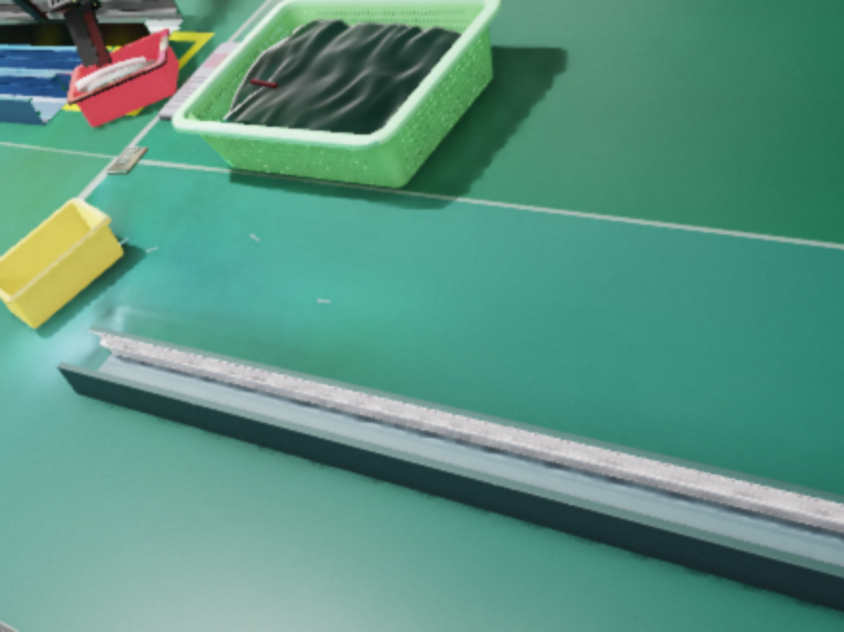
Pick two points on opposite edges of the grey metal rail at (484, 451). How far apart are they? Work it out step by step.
Actual size ≈ 7.3 cm
Opposite edges: (469, 505), (495, 416)
Size in pixels = √((495 - 469)² + (505 - 416)²) = 93 px
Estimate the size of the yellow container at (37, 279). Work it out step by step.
Actual size ≈ 15.3 cm
Opposite edges: (5, 303), (109, 217)
Size in pixels = √((109 - 5)² + (303 - 217)²) = 135 px
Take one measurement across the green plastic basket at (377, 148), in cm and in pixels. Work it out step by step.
Actual size ≈ 34.0 cm
Opposite edges: (196, 89), (484, 89)
Size in pixels = 484 - 196 = 288 px
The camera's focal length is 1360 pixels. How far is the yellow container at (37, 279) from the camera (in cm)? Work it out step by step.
Distance = focal length · actual size / size in pixels = 1360 · 15.3 / 135 = 154.1 cm
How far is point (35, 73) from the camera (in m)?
1.95
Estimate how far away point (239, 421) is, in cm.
123.2
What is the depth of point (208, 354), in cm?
130.6
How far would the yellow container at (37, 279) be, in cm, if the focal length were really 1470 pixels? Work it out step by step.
Distance = focal length · actual size / size in pixels = 1470 · 15.3 / 135 = 166.6 cm
